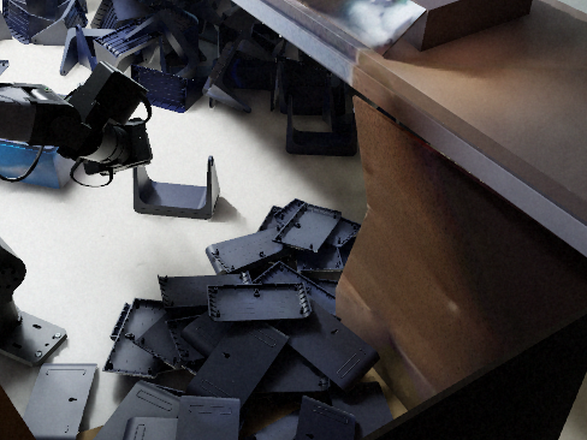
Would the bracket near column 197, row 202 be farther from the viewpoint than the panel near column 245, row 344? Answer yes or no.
Yes
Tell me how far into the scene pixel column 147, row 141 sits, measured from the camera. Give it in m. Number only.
1.11
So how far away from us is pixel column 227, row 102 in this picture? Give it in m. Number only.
1.55
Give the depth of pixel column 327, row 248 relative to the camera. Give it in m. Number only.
1.22
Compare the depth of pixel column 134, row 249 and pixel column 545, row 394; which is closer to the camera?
pixel column 545, row 394
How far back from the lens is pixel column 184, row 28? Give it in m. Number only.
1.66
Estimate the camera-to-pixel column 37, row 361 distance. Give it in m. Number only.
1.03
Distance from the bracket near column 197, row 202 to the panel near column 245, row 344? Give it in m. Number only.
0.38
